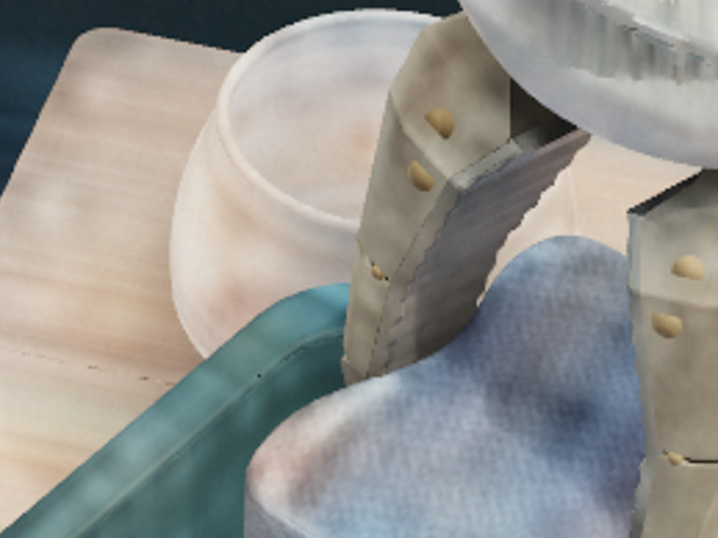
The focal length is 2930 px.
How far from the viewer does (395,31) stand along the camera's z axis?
82.9 centimetres

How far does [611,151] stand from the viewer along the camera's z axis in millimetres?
892

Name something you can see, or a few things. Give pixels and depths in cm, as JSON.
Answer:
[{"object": "blue grey sponge", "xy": [525, 434], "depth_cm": 61.2}]

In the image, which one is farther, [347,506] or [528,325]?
[528,325]

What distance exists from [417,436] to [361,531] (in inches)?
1.13

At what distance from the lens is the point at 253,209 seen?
0.77m

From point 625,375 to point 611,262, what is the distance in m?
0.04

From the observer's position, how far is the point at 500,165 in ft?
1.88

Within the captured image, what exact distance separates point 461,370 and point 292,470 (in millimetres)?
47

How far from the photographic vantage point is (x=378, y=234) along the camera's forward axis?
600 mm

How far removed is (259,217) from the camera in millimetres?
772

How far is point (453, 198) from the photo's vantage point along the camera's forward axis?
22.81 inches

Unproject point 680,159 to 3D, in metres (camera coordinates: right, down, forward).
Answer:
(0.059, -0.020, 0.542)

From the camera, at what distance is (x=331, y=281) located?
0.77 m

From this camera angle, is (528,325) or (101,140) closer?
(528,325)

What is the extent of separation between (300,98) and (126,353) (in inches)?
3.74

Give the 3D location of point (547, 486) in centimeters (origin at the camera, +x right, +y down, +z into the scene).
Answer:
(3.8, 4.4, 60.1)
